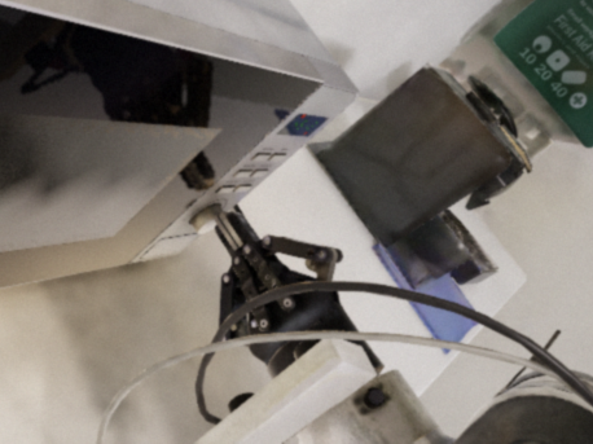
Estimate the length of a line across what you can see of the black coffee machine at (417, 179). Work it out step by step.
Real size ≈ 26.0 cm
Endpoints: (362, 221), (498, 119)
Apparent size = sqrt((498 - 362)^2 + (221 - 119)^2) = 170 px
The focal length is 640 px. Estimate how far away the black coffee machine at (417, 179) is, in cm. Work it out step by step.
Distance from the camera = focal length * real size / apparent size = 640 * 26.0 / 170 = 97.9 cm
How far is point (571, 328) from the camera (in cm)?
156.2
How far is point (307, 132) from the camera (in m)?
0.526
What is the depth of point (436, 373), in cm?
91.0
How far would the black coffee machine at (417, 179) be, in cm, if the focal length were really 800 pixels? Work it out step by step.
Distance from the camera = focal length * real size / apparent size = 800 * 26.0 / 170 = 122.4 cm
